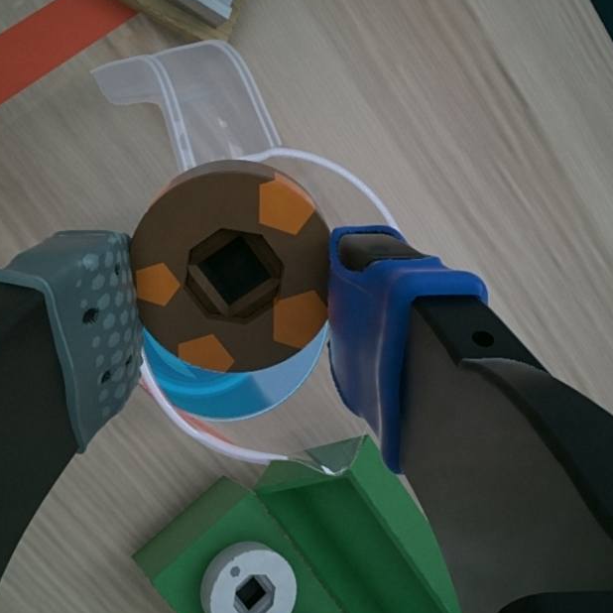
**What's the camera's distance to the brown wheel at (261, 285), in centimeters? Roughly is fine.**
12 cm

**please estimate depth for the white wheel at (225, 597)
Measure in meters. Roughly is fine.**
0.25 m

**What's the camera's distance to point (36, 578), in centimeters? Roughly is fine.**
27 cm

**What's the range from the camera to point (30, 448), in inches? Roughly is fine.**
4 in

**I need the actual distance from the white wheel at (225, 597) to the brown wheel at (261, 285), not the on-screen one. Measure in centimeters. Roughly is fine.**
17 cm

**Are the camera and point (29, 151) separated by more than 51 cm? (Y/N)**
N

